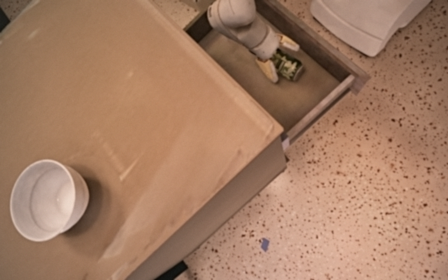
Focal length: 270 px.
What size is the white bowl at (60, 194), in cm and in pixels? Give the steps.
Real size ~ 12.5 cm
Edge pixels: (17, 229), (75, 171)
Size in the image = sqrt((75 - 17)**2 + (229 - 171)**2) = 82 px
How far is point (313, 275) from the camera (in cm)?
112.8
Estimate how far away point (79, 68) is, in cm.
52.2
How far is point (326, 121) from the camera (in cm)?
122.0
